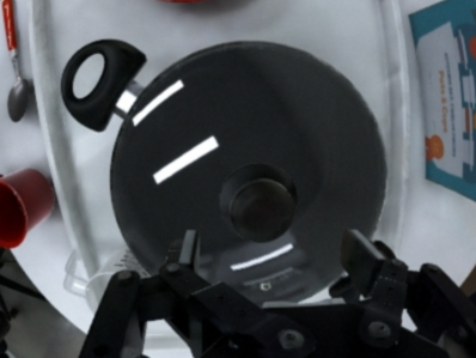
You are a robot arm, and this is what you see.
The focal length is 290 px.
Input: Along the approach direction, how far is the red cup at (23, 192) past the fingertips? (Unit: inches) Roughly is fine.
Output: 5 in
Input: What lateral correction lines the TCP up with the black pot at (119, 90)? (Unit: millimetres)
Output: left: 112 mm
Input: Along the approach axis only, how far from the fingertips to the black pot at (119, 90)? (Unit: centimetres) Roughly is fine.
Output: 9 cm
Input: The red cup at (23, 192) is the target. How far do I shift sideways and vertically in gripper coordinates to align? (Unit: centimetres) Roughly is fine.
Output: left: 26 cm, down: 1 cm
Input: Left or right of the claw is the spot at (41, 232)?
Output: left
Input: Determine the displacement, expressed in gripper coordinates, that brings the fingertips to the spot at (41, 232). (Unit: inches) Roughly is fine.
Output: left: 11 in, down: 4 in, forward: 8 in
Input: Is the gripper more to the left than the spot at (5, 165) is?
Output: no
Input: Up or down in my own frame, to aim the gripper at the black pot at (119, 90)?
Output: up
